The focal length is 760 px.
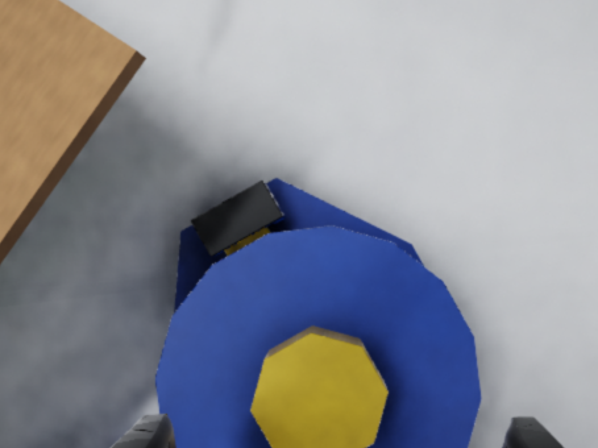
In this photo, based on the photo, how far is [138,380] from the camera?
8.23 inches

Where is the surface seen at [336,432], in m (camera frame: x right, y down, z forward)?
(0.008, 0.042, 0.151)

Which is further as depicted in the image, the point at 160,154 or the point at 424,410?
the point at 160,154

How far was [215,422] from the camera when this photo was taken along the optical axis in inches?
6.50

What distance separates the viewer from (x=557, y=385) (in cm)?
20.5

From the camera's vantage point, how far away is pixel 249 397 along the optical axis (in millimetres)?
165

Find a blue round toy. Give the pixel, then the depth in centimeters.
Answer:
(275, 423), 15.2 centimeters

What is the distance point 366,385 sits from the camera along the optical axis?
0.15 metres

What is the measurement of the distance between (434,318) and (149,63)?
105 mm

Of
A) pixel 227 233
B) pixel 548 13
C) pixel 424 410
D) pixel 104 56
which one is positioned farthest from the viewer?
pixel 548 13

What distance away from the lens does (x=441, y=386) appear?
6.43 inches

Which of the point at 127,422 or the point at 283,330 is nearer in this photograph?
the point at 283,330

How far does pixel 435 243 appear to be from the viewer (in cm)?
20.7

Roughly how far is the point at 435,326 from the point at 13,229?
0.286 ft

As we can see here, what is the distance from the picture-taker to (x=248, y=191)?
18.5 centimetres

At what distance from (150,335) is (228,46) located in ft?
0.27

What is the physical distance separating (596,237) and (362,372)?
0.302 feet

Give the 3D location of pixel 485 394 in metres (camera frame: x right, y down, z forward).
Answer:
(0.052, 0.048, 0.205)
